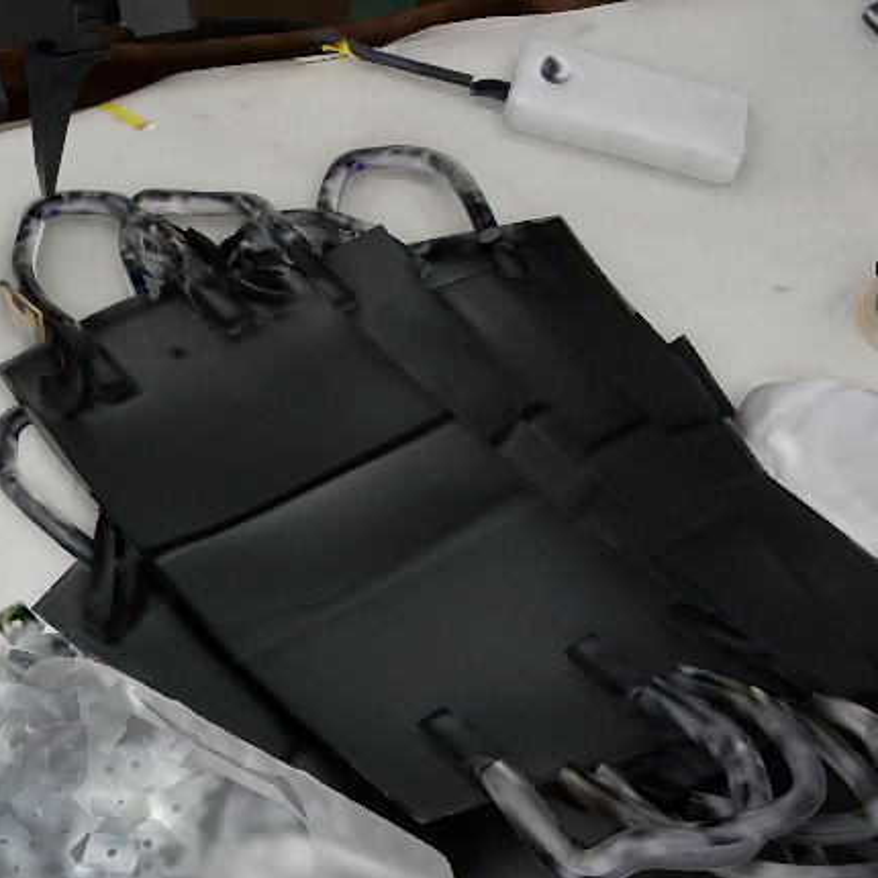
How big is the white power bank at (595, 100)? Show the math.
Real span ≈ 15.4 cm
Edges: (512, 79), (745, 140)
Span in pixels = sqrt((745 - 512)^2 + (140 - 79)^2) = 241 px
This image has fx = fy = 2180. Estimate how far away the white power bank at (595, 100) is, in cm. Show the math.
Depth = focal length * real span / span in pixels = 2180 * 15.4 / 241 = 139.3 cm
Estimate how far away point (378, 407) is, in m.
1.247
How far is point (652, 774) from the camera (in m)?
1.072
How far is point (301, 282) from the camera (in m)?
1.301
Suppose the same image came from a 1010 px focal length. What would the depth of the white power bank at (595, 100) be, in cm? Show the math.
Depth = focal length * real span / span in pixels = 1010 * 15.4 / 241 = 64.5 cm
